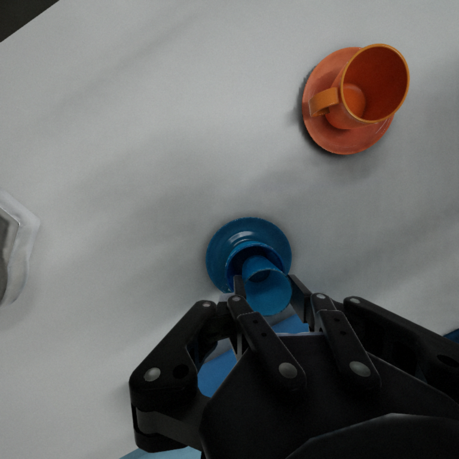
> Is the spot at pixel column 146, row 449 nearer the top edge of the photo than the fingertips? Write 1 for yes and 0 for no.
0
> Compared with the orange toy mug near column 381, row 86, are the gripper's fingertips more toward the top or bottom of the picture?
bottom
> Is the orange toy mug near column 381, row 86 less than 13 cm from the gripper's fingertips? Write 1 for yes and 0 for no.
0
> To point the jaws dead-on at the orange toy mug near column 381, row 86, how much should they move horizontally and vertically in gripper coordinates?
right 11.3 cm; up 17.6 cm
